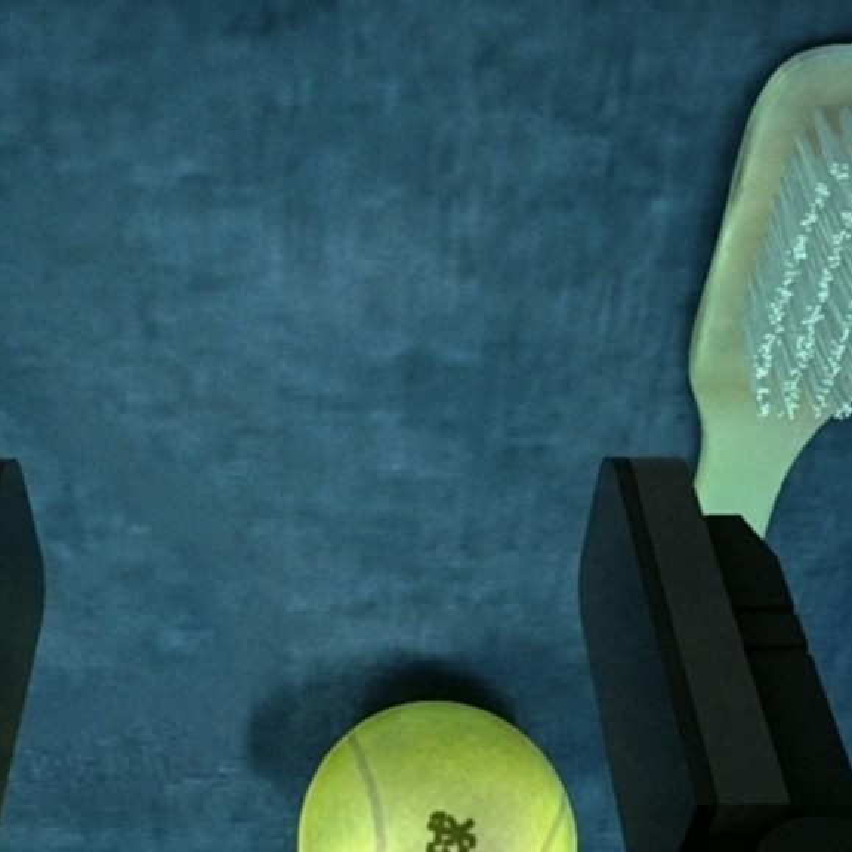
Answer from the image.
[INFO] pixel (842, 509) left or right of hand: right
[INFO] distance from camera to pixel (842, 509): 26.8 cm
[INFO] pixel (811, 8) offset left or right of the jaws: right: 7.4 cm
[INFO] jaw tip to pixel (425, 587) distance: 16.9 cm
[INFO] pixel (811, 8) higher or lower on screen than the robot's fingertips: higher
